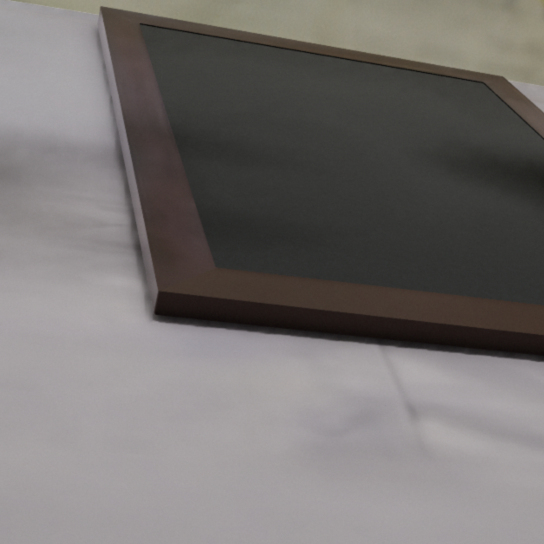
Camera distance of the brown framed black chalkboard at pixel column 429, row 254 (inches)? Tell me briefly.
Roughly 22.1 in.
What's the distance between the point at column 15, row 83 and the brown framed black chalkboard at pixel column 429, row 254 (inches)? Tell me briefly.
Straight line: 10.5 in.
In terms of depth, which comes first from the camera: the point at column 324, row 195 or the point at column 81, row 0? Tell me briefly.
That would be the point at column 324, row 195.
